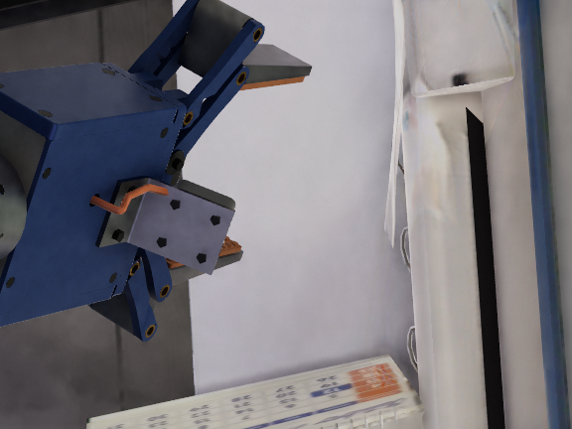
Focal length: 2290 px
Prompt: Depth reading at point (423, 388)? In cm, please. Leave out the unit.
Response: 130

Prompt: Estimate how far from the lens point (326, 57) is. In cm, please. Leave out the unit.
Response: 147

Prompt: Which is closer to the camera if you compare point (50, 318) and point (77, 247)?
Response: point (77, 247)

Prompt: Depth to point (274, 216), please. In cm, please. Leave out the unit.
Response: 146

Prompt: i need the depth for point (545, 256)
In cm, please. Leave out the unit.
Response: 119

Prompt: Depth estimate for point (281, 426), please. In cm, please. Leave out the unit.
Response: 134

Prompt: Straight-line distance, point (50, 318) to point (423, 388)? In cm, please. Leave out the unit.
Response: 104

